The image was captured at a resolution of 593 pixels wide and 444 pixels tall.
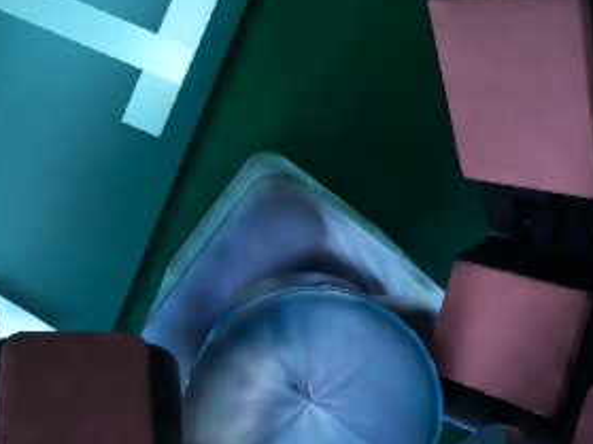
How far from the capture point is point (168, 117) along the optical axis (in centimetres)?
21.5

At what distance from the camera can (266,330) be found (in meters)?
0.115

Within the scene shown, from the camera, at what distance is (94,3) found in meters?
0.208

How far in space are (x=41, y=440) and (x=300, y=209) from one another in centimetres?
6.1

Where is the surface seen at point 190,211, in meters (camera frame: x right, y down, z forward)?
(-0.031, -0.003, 0.230)

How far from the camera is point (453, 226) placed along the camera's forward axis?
23.5 centimetres

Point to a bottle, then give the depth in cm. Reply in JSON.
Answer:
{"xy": [287, 387], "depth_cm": 11.9}

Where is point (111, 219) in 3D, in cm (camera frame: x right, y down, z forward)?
(-5.2, -0.1, 21.9)

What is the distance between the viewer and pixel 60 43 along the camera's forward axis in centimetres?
21.0

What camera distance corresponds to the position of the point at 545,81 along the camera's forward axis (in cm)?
10.3

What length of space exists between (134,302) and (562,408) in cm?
15.1

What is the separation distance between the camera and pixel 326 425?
12.1 centimetres

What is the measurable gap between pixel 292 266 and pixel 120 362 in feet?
0.114

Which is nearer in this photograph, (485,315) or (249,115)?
(485,315)

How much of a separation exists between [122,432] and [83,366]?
12mm

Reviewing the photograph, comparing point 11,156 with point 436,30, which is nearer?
point 436,30

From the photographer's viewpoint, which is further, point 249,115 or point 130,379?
point 249,115

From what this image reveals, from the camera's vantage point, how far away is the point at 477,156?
11.8cm
